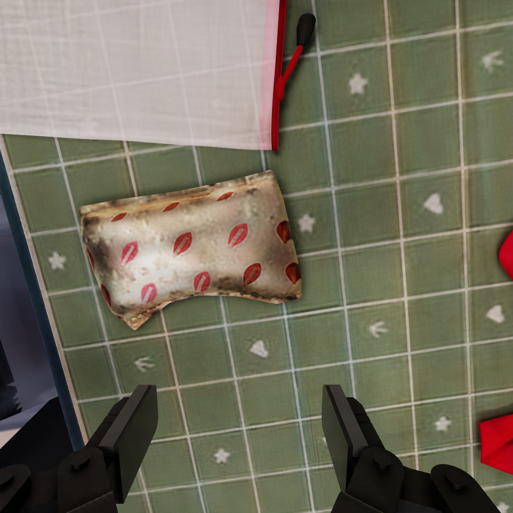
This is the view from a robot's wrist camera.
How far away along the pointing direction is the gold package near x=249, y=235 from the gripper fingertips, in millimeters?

~97 mm

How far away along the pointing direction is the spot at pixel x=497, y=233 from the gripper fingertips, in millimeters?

~123 mm

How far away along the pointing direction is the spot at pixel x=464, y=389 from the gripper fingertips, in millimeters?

~123 mm

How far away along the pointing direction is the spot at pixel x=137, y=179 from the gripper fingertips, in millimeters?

~118 mm

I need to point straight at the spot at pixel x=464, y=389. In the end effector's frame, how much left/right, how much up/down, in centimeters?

right by 19.1 cm / down by 7.5 cm

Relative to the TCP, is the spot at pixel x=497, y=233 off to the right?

yes

